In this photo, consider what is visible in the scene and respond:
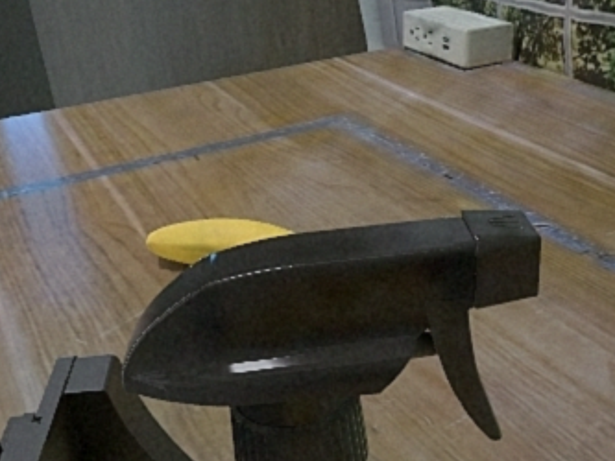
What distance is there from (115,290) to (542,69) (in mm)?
602

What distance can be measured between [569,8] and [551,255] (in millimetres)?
427

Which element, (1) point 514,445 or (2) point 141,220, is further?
(2) point 141,220

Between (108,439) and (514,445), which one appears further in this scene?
(514,445)

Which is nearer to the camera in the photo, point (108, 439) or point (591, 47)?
point (108, 439)

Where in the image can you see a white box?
(458, 37)

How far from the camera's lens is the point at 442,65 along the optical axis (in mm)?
945

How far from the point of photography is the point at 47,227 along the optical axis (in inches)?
24.07

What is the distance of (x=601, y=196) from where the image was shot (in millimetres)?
586

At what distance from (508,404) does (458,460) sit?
48 millimetres

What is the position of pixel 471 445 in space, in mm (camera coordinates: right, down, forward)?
(77, 101, 357)

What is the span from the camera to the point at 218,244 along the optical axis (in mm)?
506

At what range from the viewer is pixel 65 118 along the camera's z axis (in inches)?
33.58

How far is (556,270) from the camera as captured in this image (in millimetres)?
493

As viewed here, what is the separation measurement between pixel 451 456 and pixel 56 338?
0.816 feet

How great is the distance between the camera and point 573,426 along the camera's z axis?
1.184 ft

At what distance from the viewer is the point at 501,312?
0.45 m

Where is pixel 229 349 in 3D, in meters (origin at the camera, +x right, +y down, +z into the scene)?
(-0.016, 0.025, 0.164)
